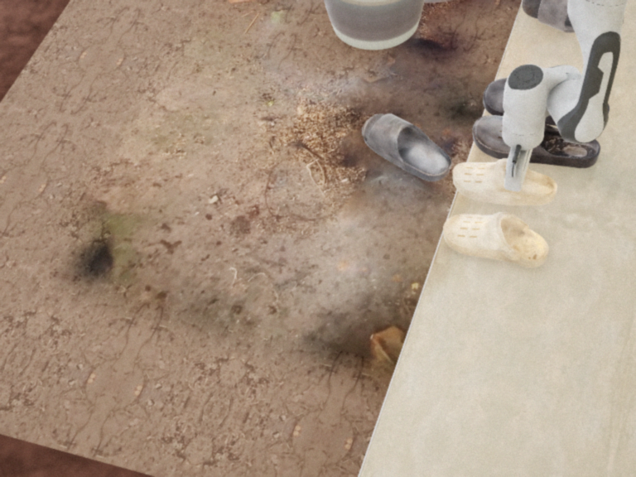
please estimate depth for the grey slide sandal at 395,136
Measure in metres. Tell me briefly. That's 2.72 m.
Report the depth value at the spot at 556,156. Measure in metres. Tell me briefly. I'd say 2.52 m.
Going by depth from the camera, is the cream clog at 474,234 the nearer one relative to the spot at 416,132? Yes
I want to know how far the grey slide sandal at 395,136 is from the cream clog at 474,234. Measure in metres. Tell me briefly. I get 0.45 m.
